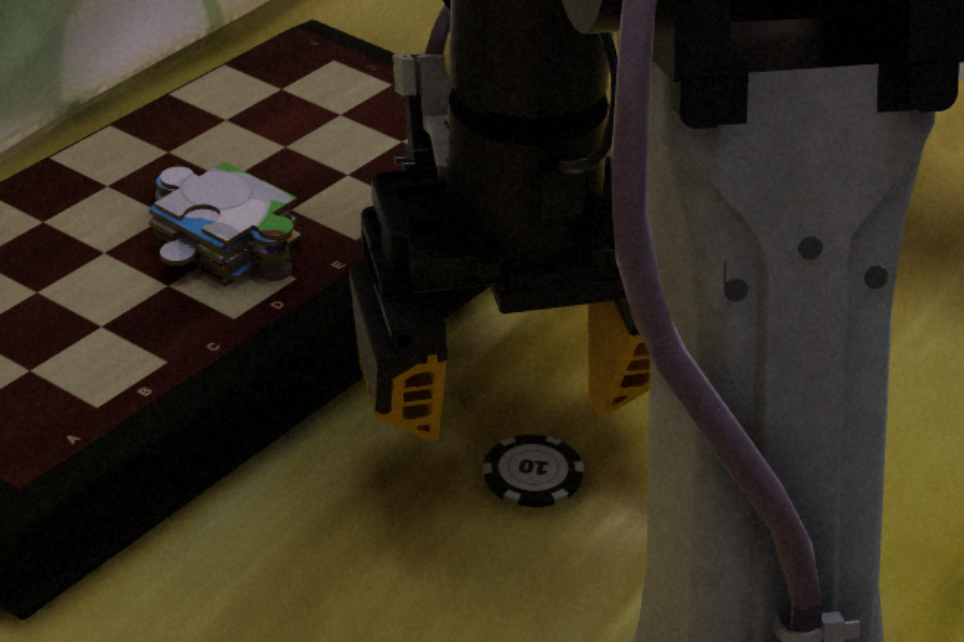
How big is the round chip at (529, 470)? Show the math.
Physical span: about 4.0 cm
Opposite edges: (483, 470), (583, 470)
Span in the image = 583 - 483 = 100 px
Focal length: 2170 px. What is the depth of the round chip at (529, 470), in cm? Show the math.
Depth = focal length * physical span / span in the image = 2170 * 4.0 / 100 = 86.8 cm
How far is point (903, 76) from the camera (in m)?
0.463
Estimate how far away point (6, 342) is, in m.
0.845
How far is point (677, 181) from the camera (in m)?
0.466
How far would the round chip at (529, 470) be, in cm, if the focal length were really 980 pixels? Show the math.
Depth = focal length * physical span / span in the image = 980 * 4.0 / 100 = 39.2 cm
